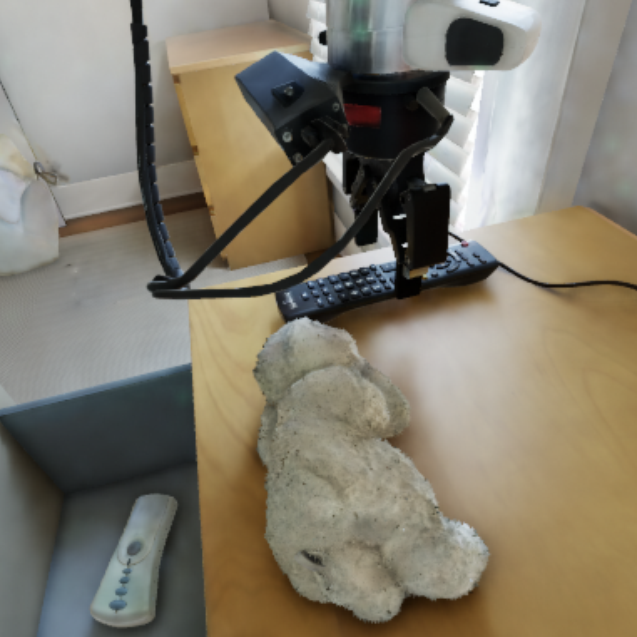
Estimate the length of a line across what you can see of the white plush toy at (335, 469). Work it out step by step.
Actual size ~ 16.7 cm
Edges: (266, 341), (404, 596)
Size in pixels = sqrt((404 - 266)**2 + (596 - 341)**2) = 290 px
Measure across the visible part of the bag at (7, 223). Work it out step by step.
Actual size ~ 58.1 cm
Edges: (7, 137), (7, 275)
Size in pixels = 275 - 137 = 138 px
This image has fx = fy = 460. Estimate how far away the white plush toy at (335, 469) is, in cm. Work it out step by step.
Distance = focal length * actual size / size in pixels = 460 * 16.7 / 290 = 26.5 cm
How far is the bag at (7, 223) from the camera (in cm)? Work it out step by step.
Distance = focal length * actual size / size in pixels = 460 * 58.1 / 138 = 193.7 cm
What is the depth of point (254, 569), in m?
0.263
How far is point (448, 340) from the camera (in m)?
0.388
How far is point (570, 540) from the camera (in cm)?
25.8
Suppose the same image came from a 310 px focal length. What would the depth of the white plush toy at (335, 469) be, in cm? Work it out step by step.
Distance = focal length * actual size / size in pixels = 310 * 16.7 / 290 = 17.9 cm
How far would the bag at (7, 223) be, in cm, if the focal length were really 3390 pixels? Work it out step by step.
Distance = focal length * actual size / size in pixels = 3390 * 58.1 / 138 = 1427.2 cm
